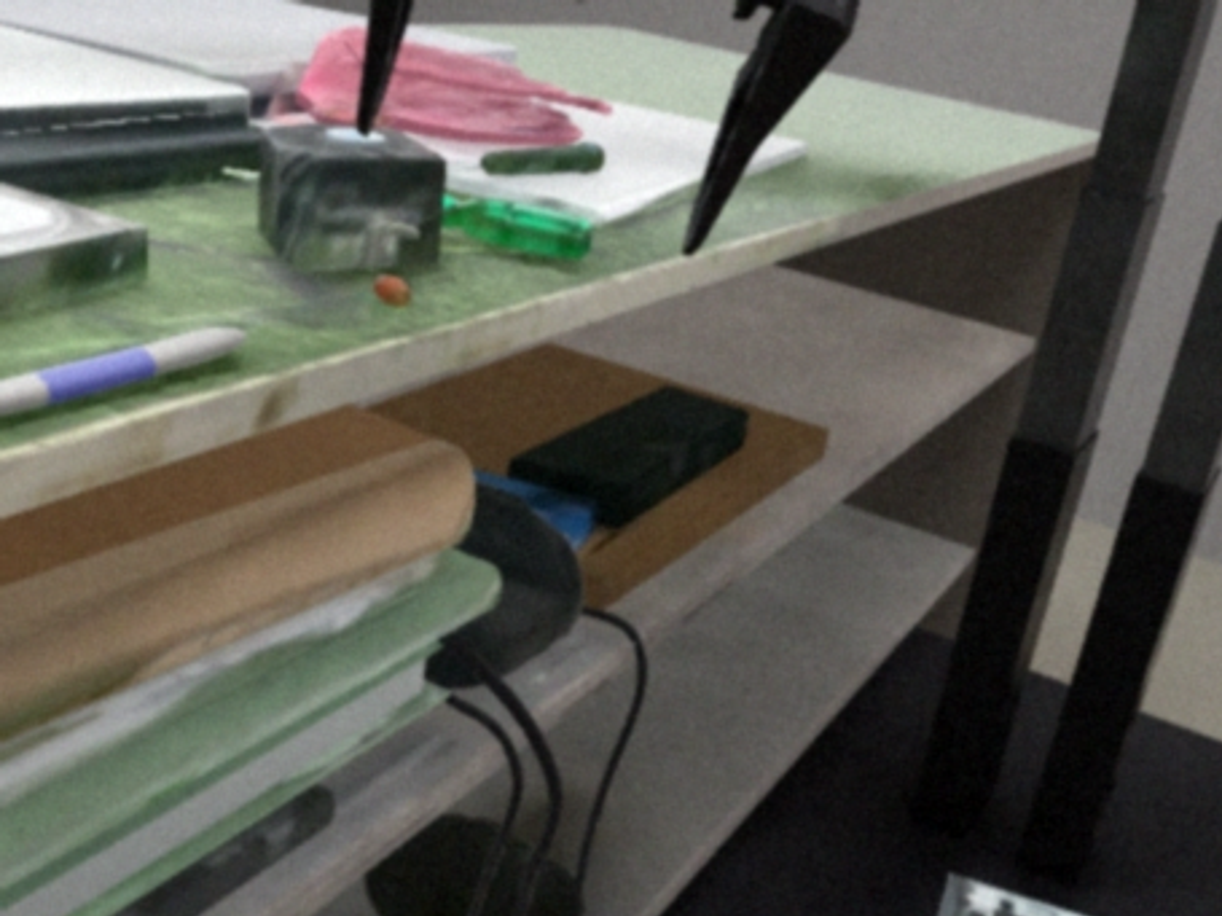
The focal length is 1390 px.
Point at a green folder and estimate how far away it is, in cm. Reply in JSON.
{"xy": [369, 643], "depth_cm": 55.5}
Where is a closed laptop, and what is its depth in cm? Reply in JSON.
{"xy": [41, 119], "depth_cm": 56.6}
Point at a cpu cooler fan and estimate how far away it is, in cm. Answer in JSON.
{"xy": [371, 200], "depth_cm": 55.2}
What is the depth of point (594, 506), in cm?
83.4
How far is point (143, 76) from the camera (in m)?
0.664
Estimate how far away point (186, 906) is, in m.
0.526
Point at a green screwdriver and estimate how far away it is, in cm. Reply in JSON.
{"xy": [482, 213], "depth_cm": 61.3}
